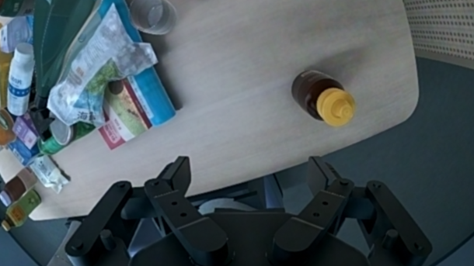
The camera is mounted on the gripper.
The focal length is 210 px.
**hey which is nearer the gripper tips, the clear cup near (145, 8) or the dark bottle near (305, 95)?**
dark bottle

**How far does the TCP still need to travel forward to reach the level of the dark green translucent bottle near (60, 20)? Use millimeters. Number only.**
49

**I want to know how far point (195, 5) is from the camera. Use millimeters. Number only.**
275

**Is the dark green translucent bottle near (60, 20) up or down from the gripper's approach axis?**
up

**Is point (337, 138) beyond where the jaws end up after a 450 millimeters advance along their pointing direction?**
No.

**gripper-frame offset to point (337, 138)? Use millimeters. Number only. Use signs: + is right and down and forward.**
[+156, +42, +188]

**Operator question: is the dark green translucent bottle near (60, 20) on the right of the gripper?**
No.

